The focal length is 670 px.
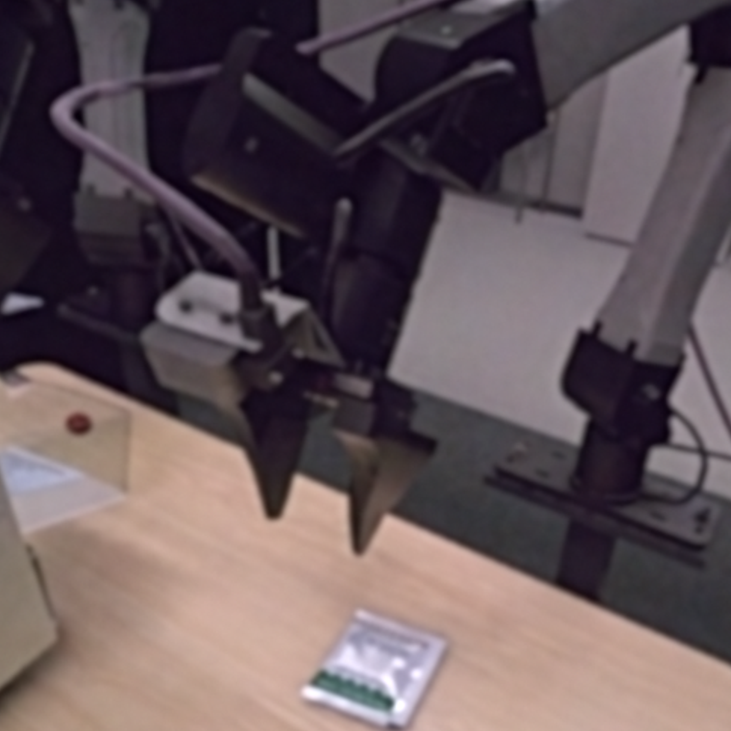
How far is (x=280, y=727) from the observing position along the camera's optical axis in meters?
0.388

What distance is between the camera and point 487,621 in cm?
46.2

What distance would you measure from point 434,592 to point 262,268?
1720mm

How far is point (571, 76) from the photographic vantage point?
1.197 feet

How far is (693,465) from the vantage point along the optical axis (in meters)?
1.868

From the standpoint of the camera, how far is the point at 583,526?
58.0 centimetres

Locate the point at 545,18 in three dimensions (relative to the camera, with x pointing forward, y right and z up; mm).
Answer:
(344, 92, 166)

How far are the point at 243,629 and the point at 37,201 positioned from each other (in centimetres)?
135.3

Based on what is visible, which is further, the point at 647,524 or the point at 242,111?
the point at 647,524

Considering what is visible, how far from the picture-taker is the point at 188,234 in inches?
73.80

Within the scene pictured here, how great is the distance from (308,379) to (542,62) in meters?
0.198

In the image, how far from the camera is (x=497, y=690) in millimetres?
406

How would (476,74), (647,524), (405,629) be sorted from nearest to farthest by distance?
1. (476,74)
2. (405,629)
3. (647,524)

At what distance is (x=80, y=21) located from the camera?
0.806 metres

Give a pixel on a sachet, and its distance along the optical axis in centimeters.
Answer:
(372, 654), 42.5 centimeters

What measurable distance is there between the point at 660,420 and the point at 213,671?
1.213 ft

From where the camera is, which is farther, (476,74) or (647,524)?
(647,524)

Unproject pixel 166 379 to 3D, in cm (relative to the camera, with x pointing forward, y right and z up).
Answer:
(29.9, -8.0, -0.9)
